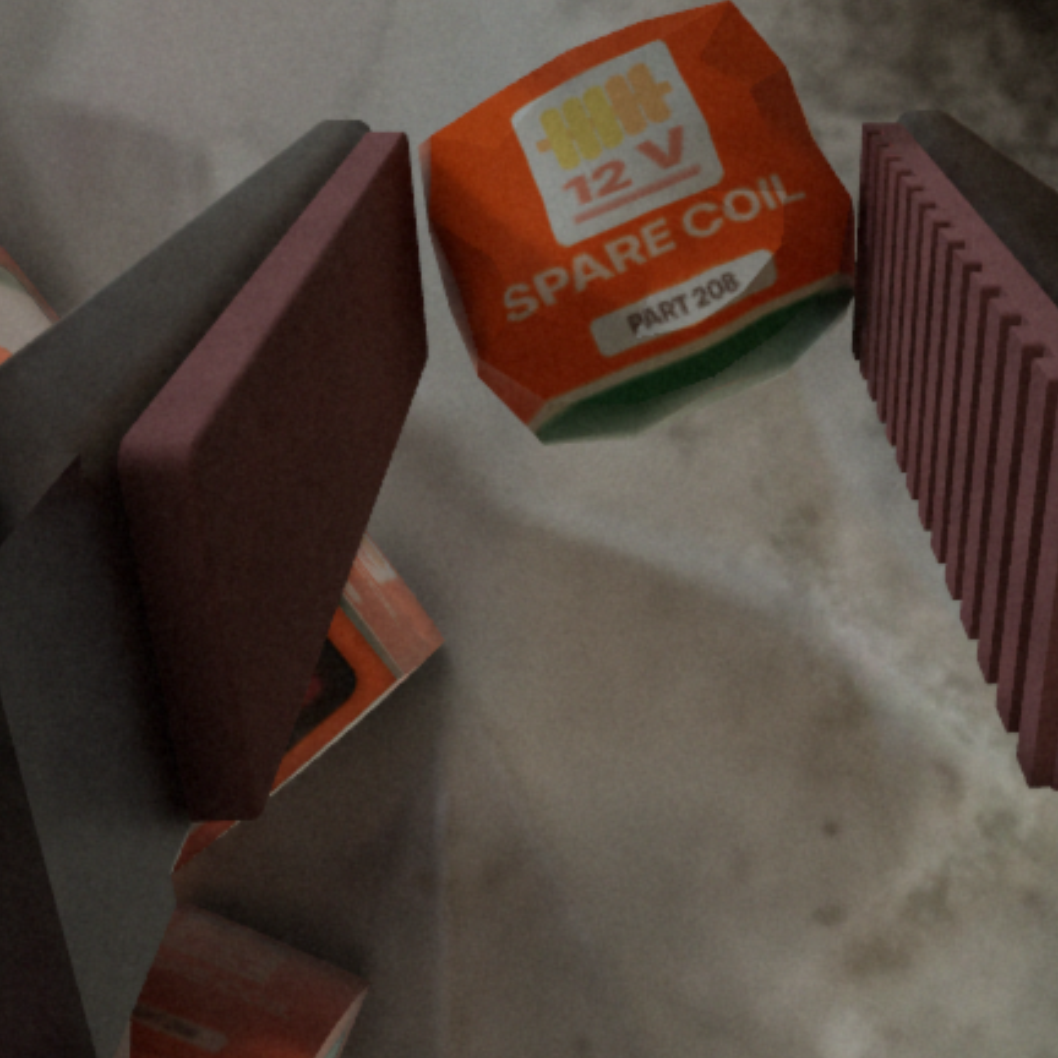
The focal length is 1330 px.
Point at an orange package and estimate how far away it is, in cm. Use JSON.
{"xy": [554, 224], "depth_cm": 9.8}
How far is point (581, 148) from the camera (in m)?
0.10
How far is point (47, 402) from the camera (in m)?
0.05
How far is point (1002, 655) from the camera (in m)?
0.07
